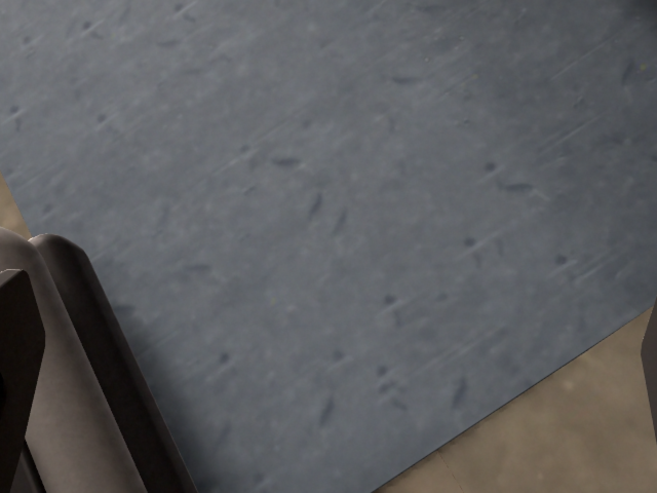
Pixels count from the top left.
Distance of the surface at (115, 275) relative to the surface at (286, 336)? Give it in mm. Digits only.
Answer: 177
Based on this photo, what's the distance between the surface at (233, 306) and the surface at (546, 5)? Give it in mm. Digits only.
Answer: 395
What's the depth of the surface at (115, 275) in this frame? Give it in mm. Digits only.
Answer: 765
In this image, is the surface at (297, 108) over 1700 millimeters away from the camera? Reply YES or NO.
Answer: NO
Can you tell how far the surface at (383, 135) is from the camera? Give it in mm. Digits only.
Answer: 749
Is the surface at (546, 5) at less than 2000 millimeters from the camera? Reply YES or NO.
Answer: YES
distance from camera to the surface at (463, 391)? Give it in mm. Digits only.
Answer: 671
